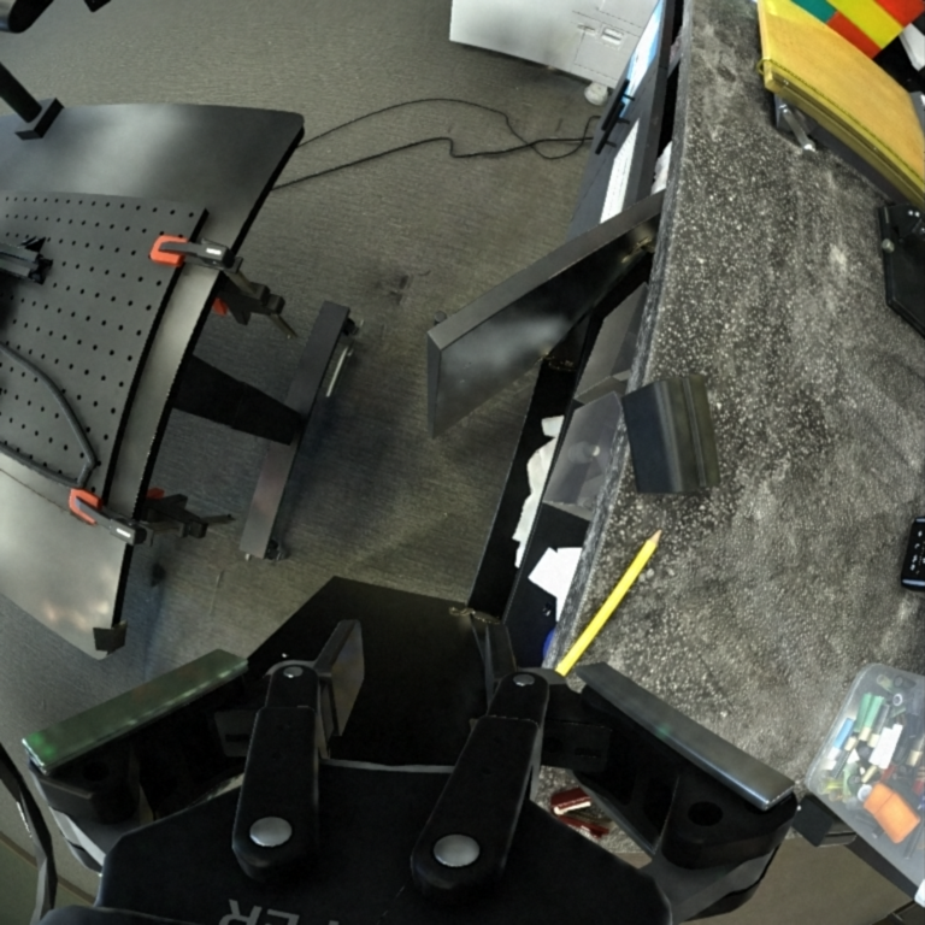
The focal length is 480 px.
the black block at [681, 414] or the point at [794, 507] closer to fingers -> The black block at [681, 414]
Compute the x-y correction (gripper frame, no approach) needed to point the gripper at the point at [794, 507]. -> 29.3 cm to the right / 1.1 cm up
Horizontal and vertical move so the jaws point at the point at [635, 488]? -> 13.6 cm to the right / 3.1 cm up
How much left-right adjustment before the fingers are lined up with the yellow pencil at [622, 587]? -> 12.4 cm to the right
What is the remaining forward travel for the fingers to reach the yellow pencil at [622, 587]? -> About 16.0 cm
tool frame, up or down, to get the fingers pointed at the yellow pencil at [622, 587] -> Down
